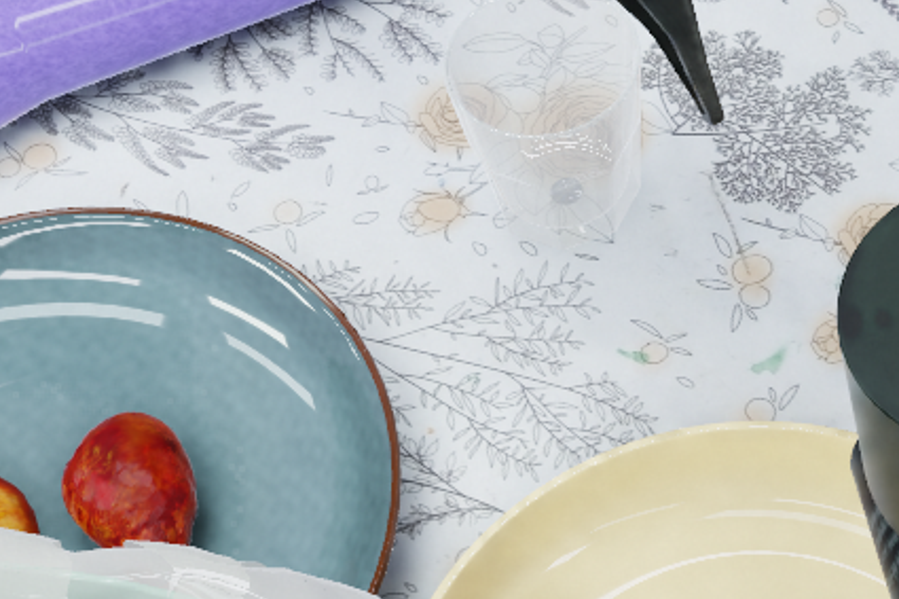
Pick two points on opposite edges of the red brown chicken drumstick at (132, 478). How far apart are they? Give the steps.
Physical size: about 3.9 cm
Edges: (61, 481), (194, 477)
Size in the image = sqrt((194 - 61)^2 + (481 - 477)^2) = 133 px
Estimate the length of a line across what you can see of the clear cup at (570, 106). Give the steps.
Physical size: about 5.6 cm
Edges: (471, 146), (640, 79)
Size in the image = sqrt((640 - 471)^2 + (146 - 79)^2) = 182 px
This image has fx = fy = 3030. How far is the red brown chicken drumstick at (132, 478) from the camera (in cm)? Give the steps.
Depth = focal length * physical size / size in the image = 3030 * 3.9 / 133 = 88.8 cm
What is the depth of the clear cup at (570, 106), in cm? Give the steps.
Depth = focal length * physical size / size in the image = 3030 * 5.6 / 182 = 93.2 cm
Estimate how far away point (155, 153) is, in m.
0.994
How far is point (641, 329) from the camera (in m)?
0.939
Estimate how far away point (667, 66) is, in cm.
100.0
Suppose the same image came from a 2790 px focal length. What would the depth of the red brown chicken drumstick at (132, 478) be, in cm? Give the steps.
Depth = focal length * physical size / size in the image = 2790 * 3.9 / 133 = 81.8 cm
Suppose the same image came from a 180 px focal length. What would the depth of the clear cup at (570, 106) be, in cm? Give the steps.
Depth = focal length * physical size / size in the image = 180 * 5.6 / 182 = 5.5 cm
